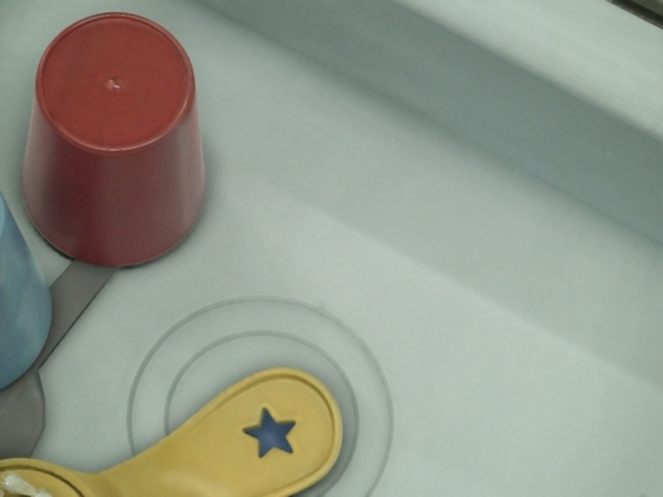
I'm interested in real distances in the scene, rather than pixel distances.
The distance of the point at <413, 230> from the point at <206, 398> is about 0.062 m.
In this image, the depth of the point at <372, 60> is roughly 0.598 m.
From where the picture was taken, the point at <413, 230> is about 0.611 m away.
